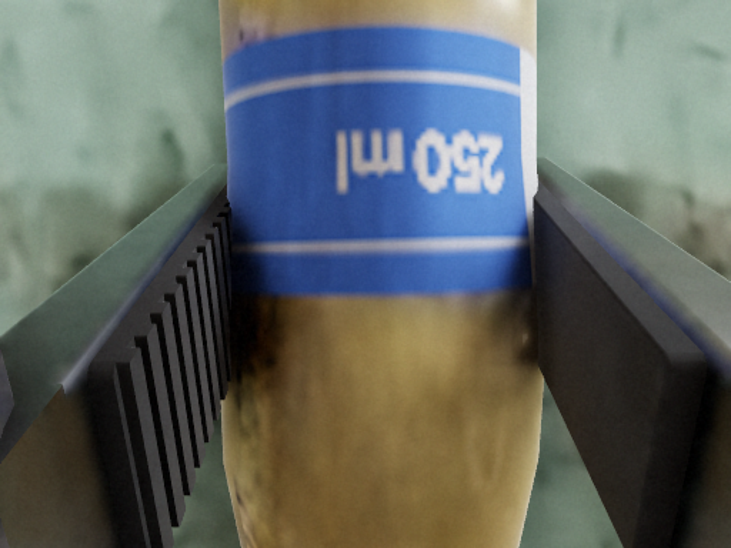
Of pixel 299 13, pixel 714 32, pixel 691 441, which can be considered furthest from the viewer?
pixel 714 32

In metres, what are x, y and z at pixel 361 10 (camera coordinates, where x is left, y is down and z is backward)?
(0.000, -0.030, -0.074)

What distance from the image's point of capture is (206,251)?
0.238ft

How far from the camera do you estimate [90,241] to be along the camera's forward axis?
0.403 feet

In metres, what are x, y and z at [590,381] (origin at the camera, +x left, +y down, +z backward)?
(-0.022, 0.011, -0.065)

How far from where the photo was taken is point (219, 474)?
125mm

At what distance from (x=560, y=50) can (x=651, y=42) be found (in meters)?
0.02

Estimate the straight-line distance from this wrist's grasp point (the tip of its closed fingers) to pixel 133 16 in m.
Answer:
0.06

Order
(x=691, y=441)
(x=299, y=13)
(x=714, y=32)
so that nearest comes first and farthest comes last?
(x=691, y=441) < (x=299, y=13) < (x=714, y=32)

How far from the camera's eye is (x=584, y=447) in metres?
0.07

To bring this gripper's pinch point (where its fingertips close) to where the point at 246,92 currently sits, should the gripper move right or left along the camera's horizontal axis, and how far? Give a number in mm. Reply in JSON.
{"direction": "left", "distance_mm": 17}

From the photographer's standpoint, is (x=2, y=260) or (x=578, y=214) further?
(x=2, y=260)

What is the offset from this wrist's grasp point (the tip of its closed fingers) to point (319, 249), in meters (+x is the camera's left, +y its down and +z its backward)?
(0.008, 0.006, 0.035)

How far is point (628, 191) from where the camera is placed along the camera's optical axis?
12.2 centimetres

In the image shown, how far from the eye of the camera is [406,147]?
0.07m

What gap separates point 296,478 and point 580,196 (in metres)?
0.05

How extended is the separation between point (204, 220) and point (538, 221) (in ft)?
0.14

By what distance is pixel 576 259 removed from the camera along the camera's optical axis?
2.72 inches

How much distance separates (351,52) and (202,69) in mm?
56

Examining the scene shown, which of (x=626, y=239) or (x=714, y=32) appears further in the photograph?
(x=714, y=32)

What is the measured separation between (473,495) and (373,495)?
0.041 feet

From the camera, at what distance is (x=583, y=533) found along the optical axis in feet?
0.41

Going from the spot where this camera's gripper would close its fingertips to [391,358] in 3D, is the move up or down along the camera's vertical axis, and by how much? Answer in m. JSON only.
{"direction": "down", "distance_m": 0.018}

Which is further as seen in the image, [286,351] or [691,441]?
[286,351]

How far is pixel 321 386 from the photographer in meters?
0.07

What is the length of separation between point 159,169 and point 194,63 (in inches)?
0.81

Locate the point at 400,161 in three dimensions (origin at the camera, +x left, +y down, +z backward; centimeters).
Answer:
(-0.4, -1.3, -7.5)
